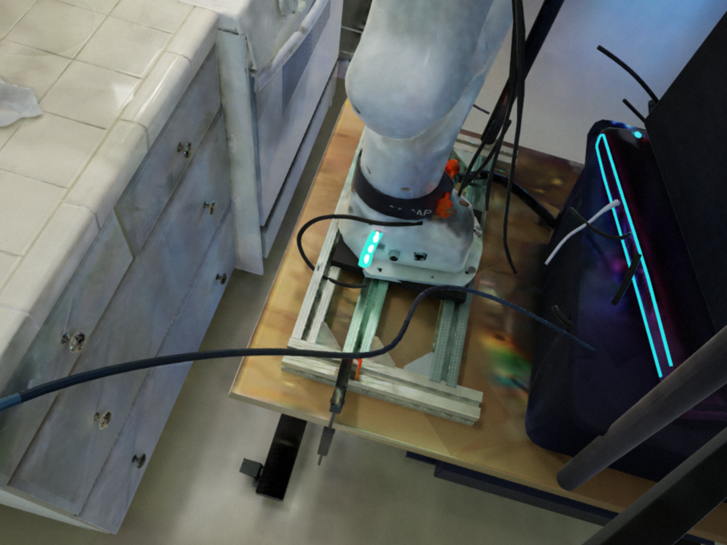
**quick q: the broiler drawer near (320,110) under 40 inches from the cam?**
Nope.

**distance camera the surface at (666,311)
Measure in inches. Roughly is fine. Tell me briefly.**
Maybe 25 inches.

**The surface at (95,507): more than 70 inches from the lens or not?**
Nope.

